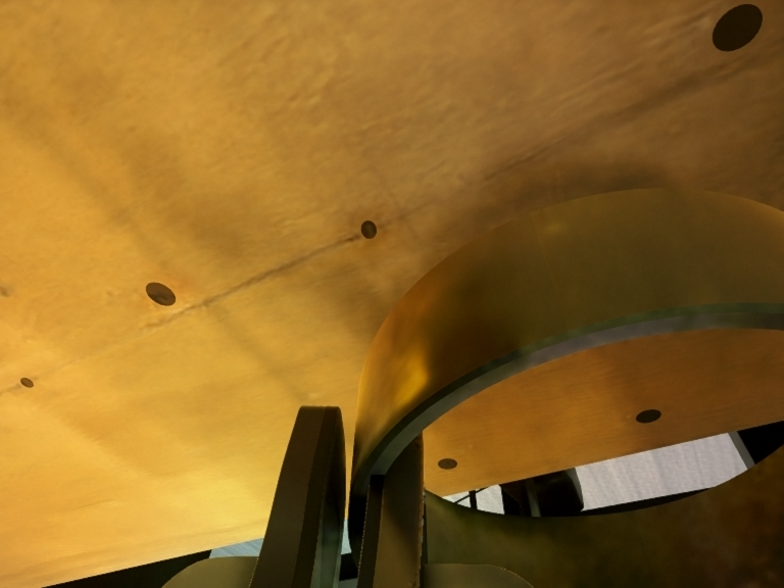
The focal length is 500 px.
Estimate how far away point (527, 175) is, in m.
0.12
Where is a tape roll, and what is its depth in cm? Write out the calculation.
Position in the image: (539, 270)
Edges: (354, 439), (768, 206)
Size in pixels = sqrt((768 - 354)^2 + (439 - 206)^2) = 475 px
Real size ≈ 6.1 cm
Distance from the camera = focal length * real size / size in pixels = 500 * 6.1 / 475 = 6.4 cm
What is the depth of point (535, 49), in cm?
10.5
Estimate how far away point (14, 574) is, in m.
0.31
